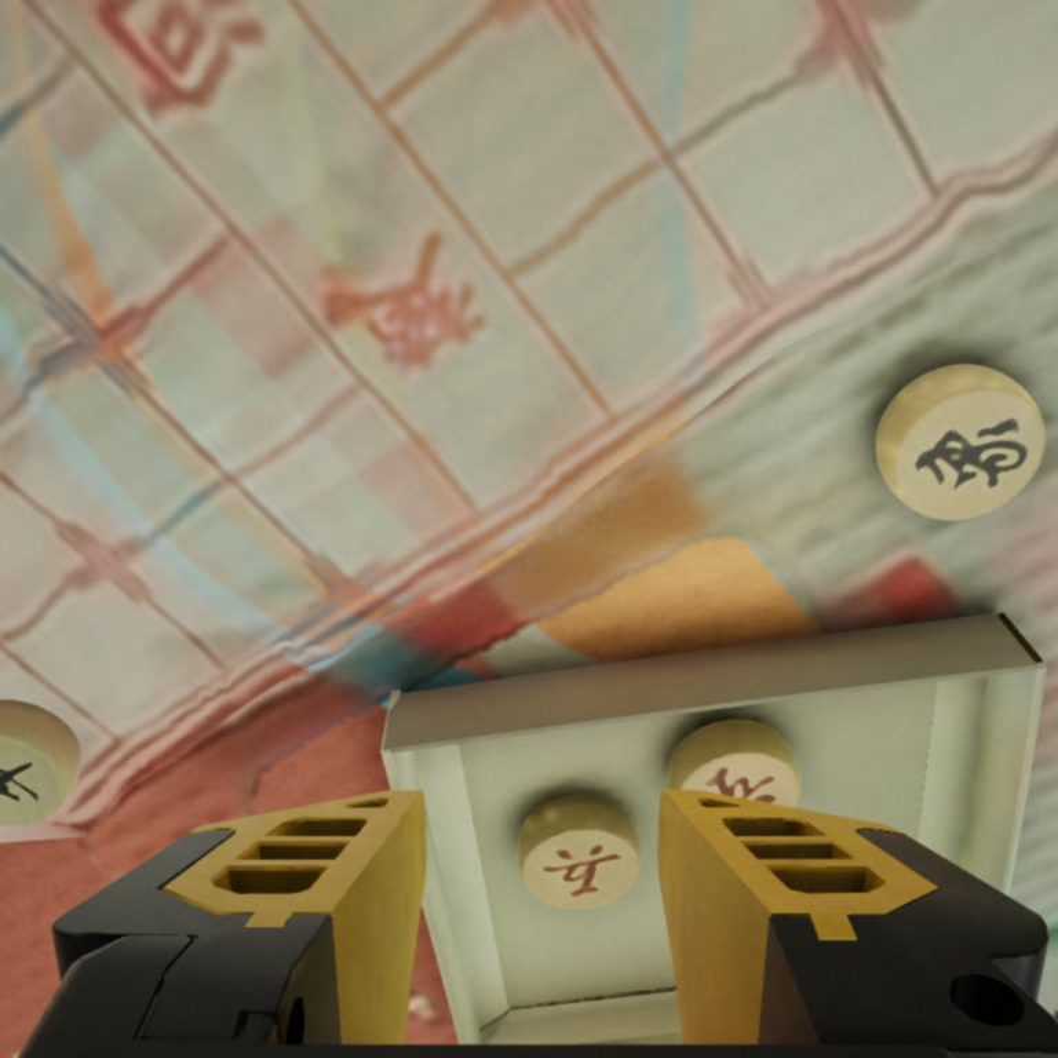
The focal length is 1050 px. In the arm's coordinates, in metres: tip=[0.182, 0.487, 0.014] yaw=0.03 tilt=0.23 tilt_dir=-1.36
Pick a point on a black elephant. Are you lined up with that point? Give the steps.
Black elephant: at (996, 447)
Going straight down, the gripper lands at: (528, 633)
Error right in the image ≈ 0.077 m
Error up in the image ≈ 0.045 m
Image right, in the arm's axes = (cos(yaw), sin(yaw)) = (cos(0.03), sin(0.03)) = (1.000, 0.030)
Image up, in the arm's axes = (-sin(yaw), cos(yaw)) = (-0.030, 1.000)
Move = error right × image right + error up × image up = 0.077 × (1.000, 0.030) + 0.045 × (-0.030, 1.000) = (0.076, 0.047) m
Goal = tip + move = (0.182, 0.487) + (0.076, 0.047) = (0.258, 0.534) m
Distance to move = √(0.076² + 0.047²) = 0.089 m
Lined up (within 0.02 m)? 0.089 ≥ 0.02, so no
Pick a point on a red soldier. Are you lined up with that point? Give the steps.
Red soldier: at (562, 843)
Going straight down, the gripper lands at: (528, 633)
Error right in the image ≈ 0.007 m
Error up in the image ≈ -0.045 m
Image right, in the arm's axes = (cos(yaw), sin(yaw)) = (cos(0.03), sin(0.03)) = (1.000, 0.030)
Image up, in the arm's axes = (-sin(yaw), cos(yaw)) = (-0.030, 1.000)
Move = error right × image right + error up × image up = 0.007 × (1.000, 0.030) + (-0.045) × (-0.030, 1.000) = (0.008, -0.045) m
Goal = tip + move = (0.182, 0.487) + (0.008, -0.045) = (0.190, 0.442) m
Distance to move = √(0.008² + (-0.045)²) = 0.046 m
Lined up (within 0.02 m)? 0.046 ≥ 0.02, so no
